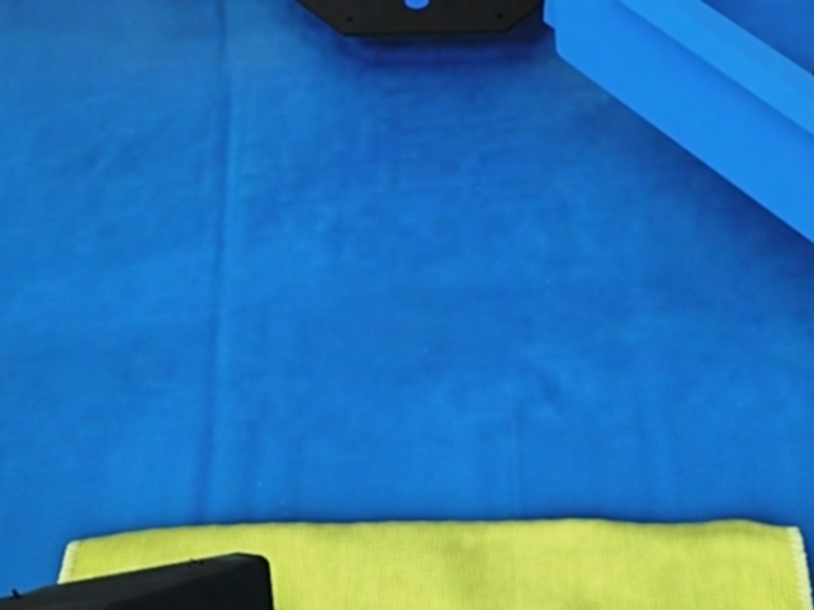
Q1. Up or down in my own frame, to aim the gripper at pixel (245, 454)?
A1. Down.

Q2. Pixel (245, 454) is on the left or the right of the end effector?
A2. Left.

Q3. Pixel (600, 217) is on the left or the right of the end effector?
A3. Right.

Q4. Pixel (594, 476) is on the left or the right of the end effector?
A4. Right.

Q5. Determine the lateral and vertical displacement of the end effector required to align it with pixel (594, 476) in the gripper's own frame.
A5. Right: 0.9 inches, down: 4.4 inches.

